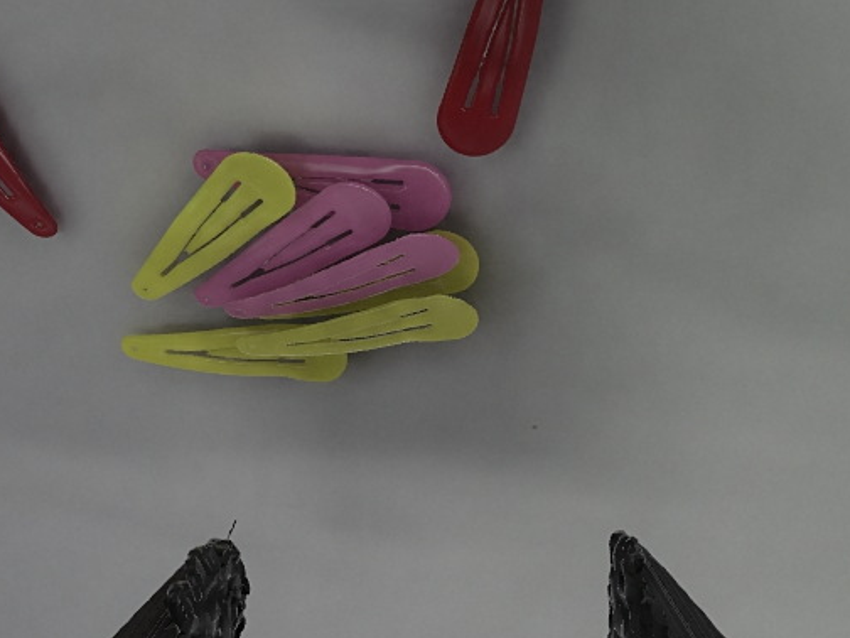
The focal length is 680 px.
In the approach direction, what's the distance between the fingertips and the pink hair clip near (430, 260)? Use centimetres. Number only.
3.2

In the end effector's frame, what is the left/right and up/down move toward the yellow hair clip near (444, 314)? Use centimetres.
right: 0.3, up: 2.3

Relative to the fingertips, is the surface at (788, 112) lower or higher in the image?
higher

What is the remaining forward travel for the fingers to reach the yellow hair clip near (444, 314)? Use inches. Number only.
1.3

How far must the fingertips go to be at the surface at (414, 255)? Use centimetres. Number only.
4.8

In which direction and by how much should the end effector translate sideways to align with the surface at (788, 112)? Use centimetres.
right: 6.2

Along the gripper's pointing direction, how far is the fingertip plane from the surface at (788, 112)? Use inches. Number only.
1.6

